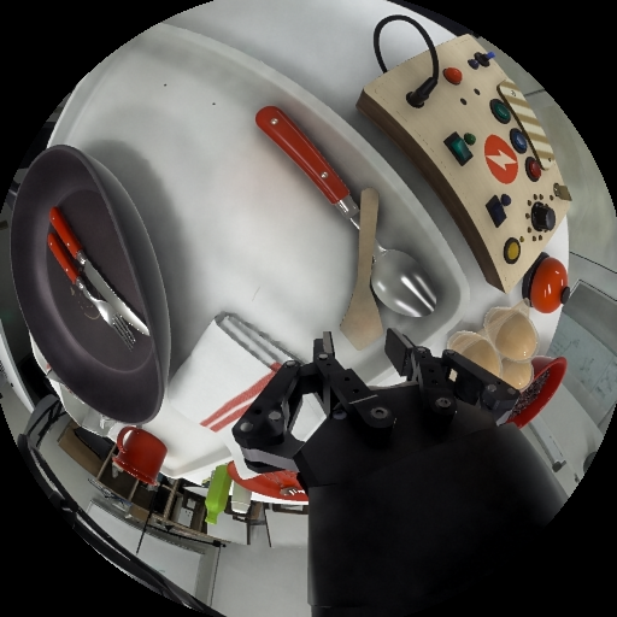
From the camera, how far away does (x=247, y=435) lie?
0.227 ft

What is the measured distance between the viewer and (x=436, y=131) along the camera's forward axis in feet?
0.30

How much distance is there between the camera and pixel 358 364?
0.19m

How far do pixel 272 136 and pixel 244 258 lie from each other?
8.9 cm

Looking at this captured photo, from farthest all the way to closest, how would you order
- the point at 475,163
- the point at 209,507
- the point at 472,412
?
the point at 209,507 → the point at 475,163 → the point at 472,412

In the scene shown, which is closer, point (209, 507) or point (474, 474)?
point (474, 474)

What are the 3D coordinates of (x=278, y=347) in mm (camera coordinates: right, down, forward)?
(-25, 34, 187)

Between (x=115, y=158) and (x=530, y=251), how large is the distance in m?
0.38

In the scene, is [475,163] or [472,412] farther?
[475,163]

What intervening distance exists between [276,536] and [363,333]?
1764 mm

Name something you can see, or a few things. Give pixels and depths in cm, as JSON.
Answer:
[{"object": "red mug", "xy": [141, 453], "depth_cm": 23.8}, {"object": "wooden utensil", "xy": [365, 318], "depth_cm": 17.1}, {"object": "wooden busy board", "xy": [489, 154], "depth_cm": 9.3}, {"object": "green bottle", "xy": [217, 505], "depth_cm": 23.9}, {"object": "spoon", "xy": [275, 125], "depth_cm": 10.6}, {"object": "dark frying pan", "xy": [95, 382], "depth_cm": 20.0}]

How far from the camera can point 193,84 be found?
0.09 meters

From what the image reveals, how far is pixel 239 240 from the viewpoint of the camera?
0.493 ft

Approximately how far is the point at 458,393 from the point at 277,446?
4.07 inches

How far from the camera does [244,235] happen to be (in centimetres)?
14.9

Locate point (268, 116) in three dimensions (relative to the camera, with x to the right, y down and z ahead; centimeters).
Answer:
(-2.6, -12.2, 10.3)

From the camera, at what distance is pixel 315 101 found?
0.09m

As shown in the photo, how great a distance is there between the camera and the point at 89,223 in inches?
5.17
